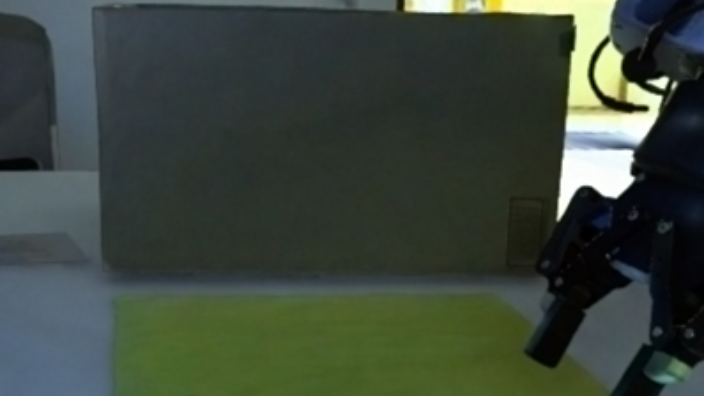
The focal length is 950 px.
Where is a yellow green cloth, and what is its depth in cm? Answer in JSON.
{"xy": [441, 365], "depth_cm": 73.0}
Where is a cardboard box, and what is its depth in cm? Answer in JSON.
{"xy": [361, 112], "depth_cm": 92.3}
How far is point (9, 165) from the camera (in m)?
1.51
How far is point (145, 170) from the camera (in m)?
0.92
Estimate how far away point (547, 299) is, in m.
0.55
